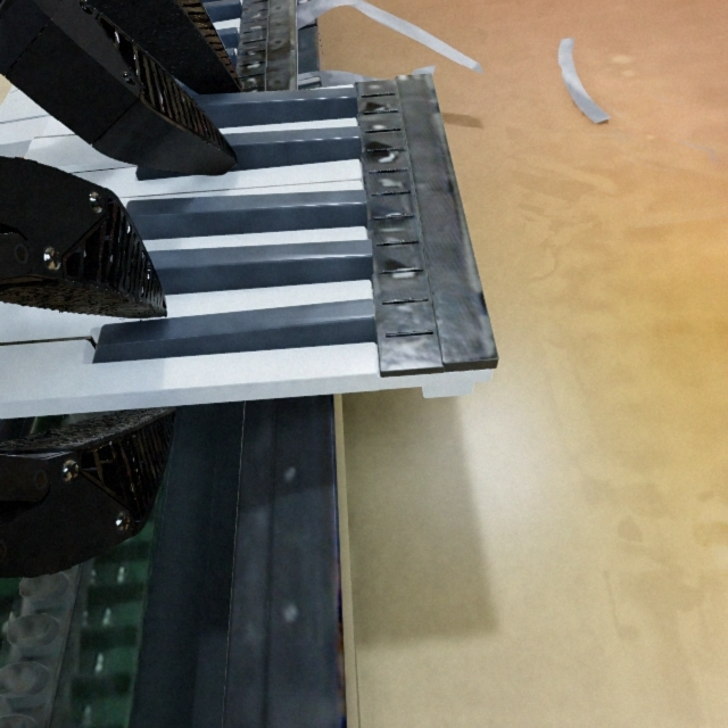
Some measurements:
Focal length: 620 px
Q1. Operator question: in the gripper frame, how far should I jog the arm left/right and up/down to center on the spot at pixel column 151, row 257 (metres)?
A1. The alignment correction needed for the spot at pixel column 151, row 257 in the gripper's frame is 0.005 metres to the left and 0.035 metres up.

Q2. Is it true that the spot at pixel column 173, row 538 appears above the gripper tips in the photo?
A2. No.

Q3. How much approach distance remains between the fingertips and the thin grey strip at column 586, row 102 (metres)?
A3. I'd say 0.236 metres.

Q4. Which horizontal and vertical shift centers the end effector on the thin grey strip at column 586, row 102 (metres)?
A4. Move 0.183 metres to the right and 0.164 metres up to align with the thin grey strip at column 586, row 102.

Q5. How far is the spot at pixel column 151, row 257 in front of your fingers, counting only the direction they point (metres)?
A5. That'd be 0.006 metres.

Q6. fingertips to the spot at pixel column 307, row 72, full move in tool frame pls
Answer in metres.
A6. Using the gripper's own axes, the move from the fingertips to the spot at pixel column 307, row 72 is 0.009 metres to the right, 0.172 metres up and 0.184 metres forward.

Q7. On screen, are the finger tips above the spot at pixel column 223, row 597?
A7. Yes.

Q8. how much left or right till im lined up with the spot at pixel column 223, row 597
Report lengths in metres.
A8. 0.011 metres to the right.

